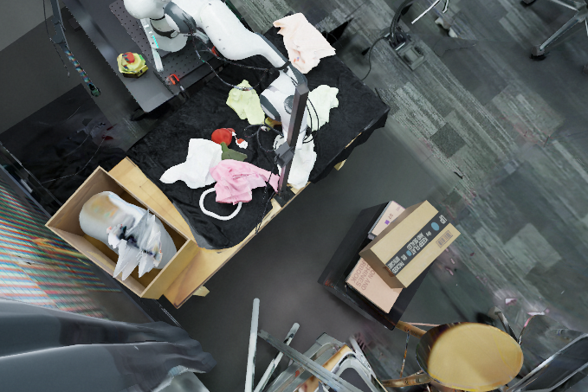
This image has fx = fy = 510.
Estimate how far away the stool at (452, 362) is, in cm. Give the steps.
Physical size ~ 26.5 cm
Endpoints: (451, 387), (455, 322)
Size in pixels = sqrt((455 - 451)**2 + (387 - 322)**2) = 65 px
Distance = focal length * physical size / size in pixels = 510 * 26.5 / 65 = 207.9 cm
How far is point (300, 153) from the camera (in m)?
2.036
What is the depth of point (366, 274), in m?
2.395
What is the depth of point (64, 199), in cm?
289.1
